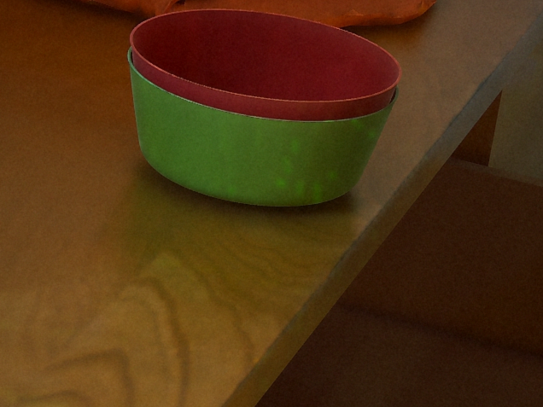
distance the green bowl at x=252, y=165 and the red bowl at x=312, y=72
[metres] Number only.
Answer: 0.105
Find the distance between the green bowl at x=252, y=165 and the camera. [metres] Number only.
Answer: 1.106
What's the as-the-crow-flies distance from the surface at x=436, y=221 to the surface at x=470, y=402 in metres? Number only.
Answer: 0.121
Determine whether the surface at x=470, y=402 or the red bowl at x=312, y=72 is closer to the camera.
Answer: red bowl at x=312, y=72
please estimate depth for the surface at x=244, y=148
[metres] Number only.
Answer: 1.101
At what distance from the camera does the surface at x=342, y=39 appear in metres? Number only.
Answer: 1.190
What's the z-distance of the surface at x=211, y=38 from the camera in metres? Number only.
Answer: 1.195
camera to the surface at x=487, y=356 longer than camera to the surface at x=204, y=84?
Answer: yes
